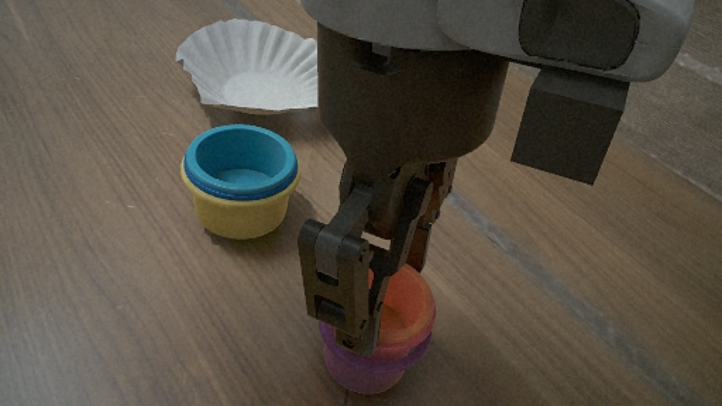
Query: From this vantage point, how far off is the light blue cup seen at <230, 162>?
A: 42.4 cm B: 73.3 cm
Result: A: 42.4 cm
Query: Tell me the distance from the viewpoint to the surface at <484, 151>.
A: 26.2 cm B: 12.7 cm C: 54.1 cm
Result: C: 54.1 cm
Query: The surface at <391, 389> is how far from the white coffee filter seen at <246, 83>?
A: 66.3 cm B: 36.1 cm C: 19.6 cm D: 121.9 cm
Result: B: 36.1 cm
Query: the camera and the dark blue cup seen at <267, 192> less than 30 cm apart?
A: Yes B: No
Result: B: No
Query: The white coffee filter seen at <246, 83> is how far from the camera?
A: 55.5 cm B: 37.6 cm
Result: A: 55.5 cm
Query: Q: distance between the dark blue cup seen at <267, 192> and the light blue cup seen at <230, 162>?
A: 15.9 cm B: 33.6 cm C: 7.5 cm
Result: C: 7.5 cm
